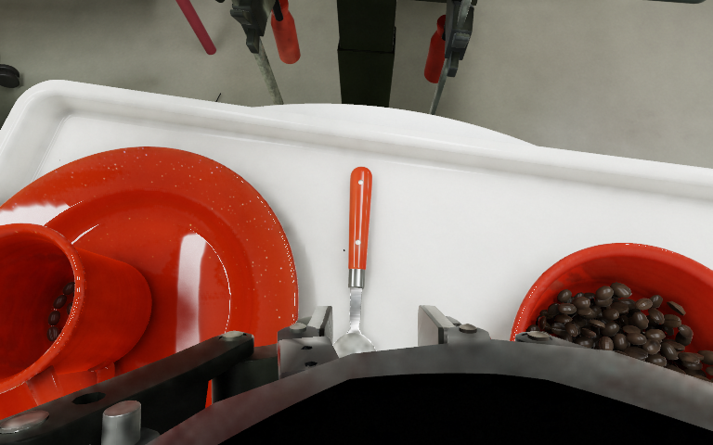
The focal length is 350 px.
- distance between the red handled spoon seen at column 356, row 216 and point column 375, row 116: 4.2 inches
- the red handled spoon seen at column 356, row 216 camera range: 10.6 inches
- distance camera to point column 202, row 61: 48.9 inches
- est. distance point column 24, row 235 to point column 1, row 285: 2.1 inches
- point column 24, row 235 depth estimate: 7.8 inches
- range to point column 1, row 285: 8.7 inches
